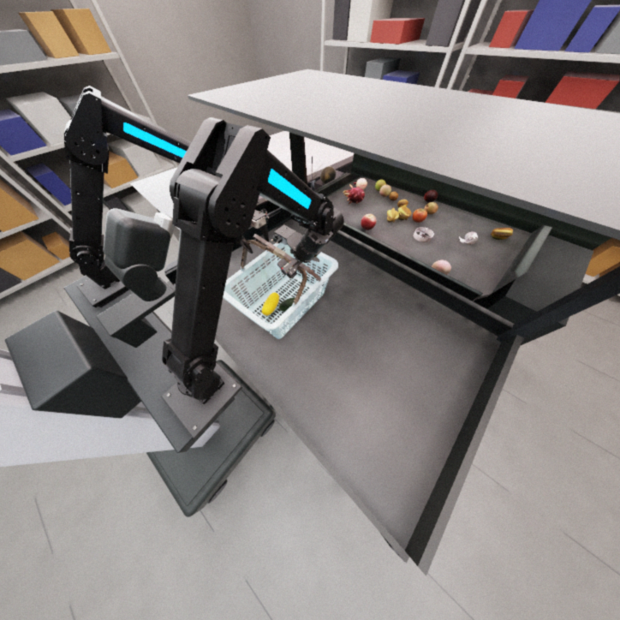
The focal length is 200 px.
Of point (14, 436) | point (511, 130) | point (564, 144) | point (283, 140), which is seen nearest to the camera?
point (14, 436)

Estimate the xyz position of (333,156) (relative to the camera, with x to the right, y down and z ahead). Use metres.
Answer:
(0.196, -1.320, 1.690)

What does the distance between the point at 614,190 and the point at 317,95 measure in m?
0.910

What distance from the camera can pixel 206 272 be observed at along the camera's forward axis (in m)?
0.254

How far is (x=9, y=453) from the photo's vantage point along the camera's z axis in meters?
0.367

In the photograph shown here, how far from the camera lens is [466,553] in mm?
1052

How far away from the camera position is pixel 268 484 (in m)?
1.190

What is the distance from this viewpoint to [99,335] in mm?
518

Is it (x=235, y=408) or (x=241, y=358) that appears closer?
(x=241, y=358)

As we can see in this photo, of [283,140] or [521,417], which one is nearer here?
[521,417]

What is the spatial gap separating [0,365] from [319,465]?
139.2cm

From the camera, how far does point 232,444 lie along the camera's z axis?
1079mm

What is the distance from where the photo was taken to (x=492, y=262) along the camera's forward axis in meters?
0.993

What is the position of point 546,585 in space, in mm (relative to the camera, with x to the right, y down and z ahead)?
(1155, 1348, 1000)

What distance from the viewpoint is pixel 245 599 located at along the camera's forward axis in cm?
96.2

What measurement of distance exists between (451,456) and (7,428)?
103.1 cm

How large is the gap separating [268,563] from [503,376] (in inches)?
56.40
